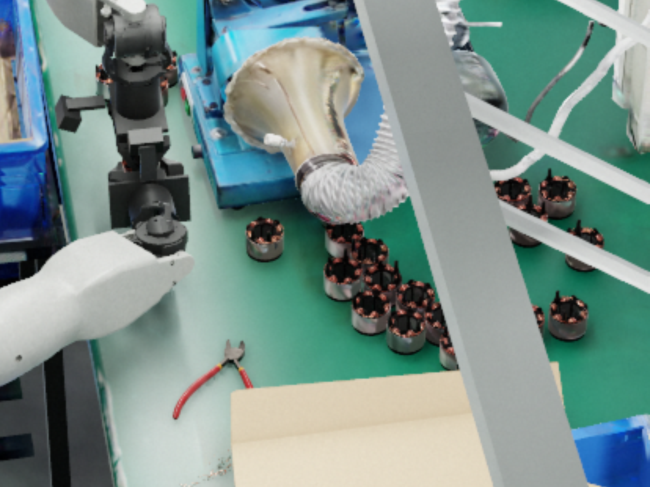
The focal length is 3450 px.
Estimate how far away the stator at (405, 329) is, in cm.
435.0
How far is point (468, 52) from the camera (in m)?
4.445
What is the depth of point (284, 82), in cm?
437.7
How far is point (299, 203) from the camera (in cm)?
450.2
